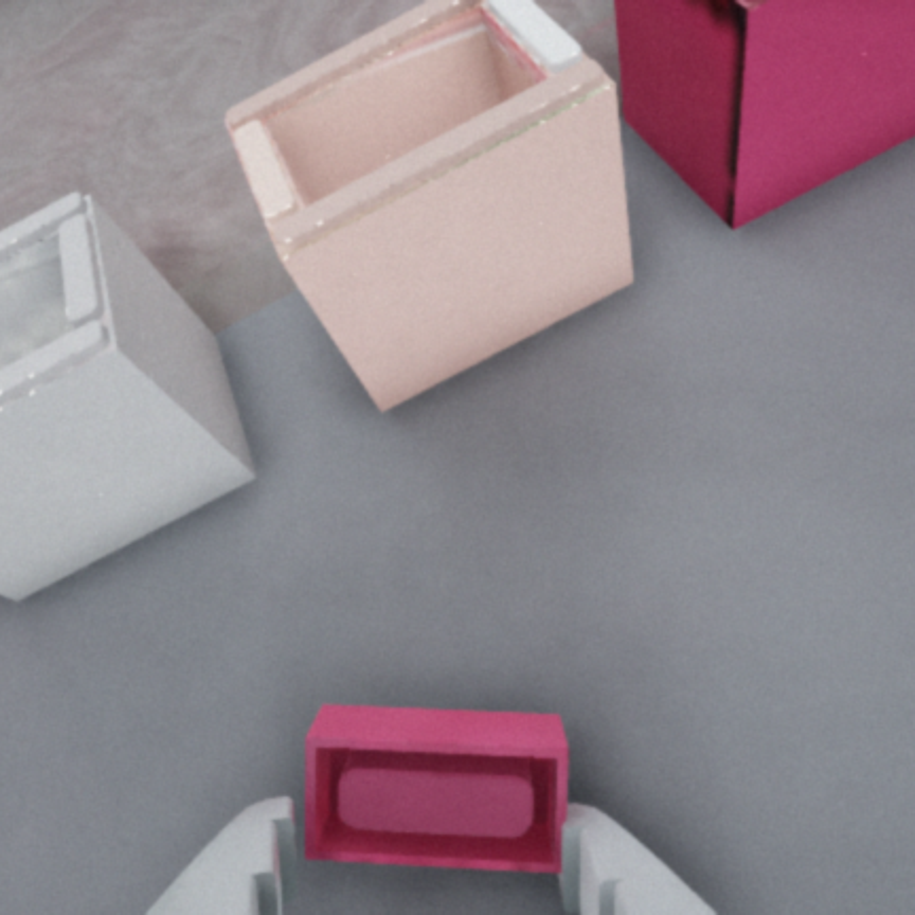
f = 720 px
Is the peach box at (496, 229) left or right of the gripper, and by how much?
Right 1.1 cm
Should the gripper go up or down in the onboard camera view so it's aimed squarely at the peach box at (496, 229)?
Up
What's the forward offset of the peach box at (496, 229) from the fingertips along the tool axis?
Roughly 4.9 cm
